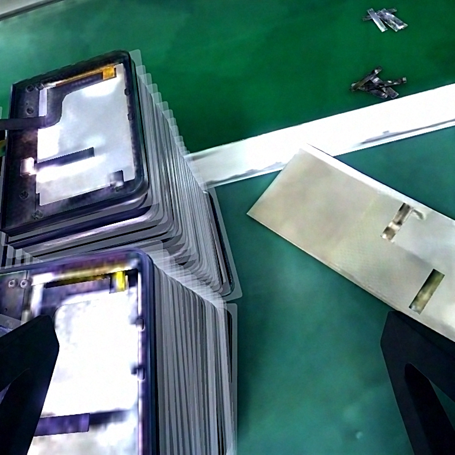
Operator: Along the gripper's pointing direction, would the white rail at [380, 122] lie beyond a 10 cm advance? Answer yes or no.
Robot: Yes.
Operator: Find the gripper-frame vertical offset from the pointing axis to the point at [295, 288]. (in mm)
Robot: Down 138 mm.
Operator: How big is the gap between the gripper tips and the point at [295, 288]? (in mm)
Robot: About 244 mm.
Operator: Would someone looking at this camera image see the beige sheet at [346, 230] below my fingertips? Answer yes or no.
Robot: No.
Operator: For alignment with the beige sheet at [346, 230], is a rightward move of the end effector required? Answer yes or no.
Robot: Yes.
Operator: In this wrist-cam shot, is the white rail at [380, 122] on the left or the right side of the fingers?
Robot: Right.
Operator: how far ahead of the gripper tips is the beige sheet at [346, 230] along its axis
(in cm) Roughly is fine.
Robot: About 23 cm.
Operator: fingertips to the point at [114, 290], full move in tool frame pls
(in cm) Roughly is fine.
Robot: Left 5 cm; down 4 cm; forward 6 cm.
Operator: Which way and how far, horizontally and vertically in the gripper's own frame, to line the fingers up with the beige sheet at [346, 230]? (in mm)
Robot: Right 122 mm; down 95 mm.
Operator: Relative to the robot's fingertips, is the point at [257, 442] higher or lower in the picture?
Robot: Lower.
